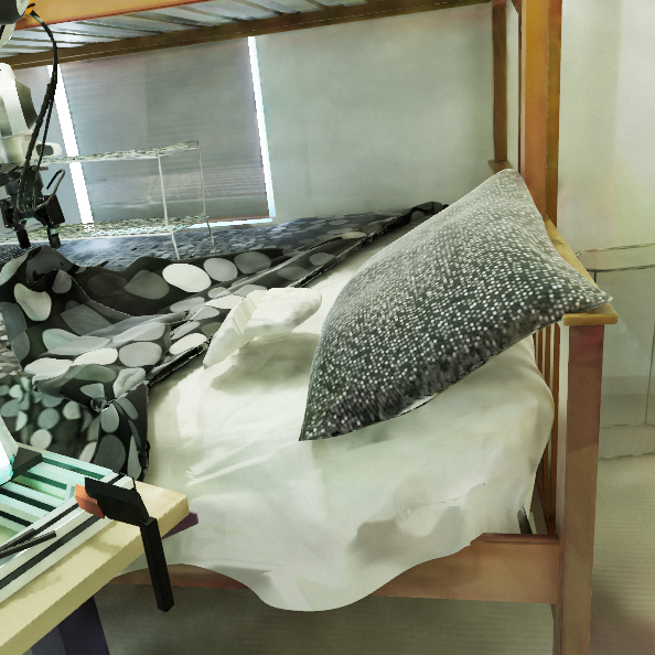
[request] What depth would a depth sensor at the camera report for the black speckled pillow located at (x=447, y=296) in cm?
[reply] 96.4 cm
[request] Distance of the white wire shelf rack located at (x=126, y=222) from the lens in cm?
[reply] 195.5 cm
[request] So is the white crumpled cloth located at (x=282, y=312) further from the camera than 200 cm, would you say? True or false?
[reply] false
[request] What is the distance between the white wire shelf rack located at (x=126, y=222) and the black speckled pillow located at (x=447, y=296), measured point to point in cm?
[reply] 126.8 cm
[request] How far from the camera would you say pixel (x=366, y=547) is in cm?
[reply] 107.6 cm
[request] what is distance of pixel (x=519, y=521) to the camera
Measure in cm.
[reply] 110.5 cm
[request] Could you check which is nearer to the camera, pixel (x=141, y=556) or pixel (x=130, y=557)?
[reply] pixel (x=130, y=557)
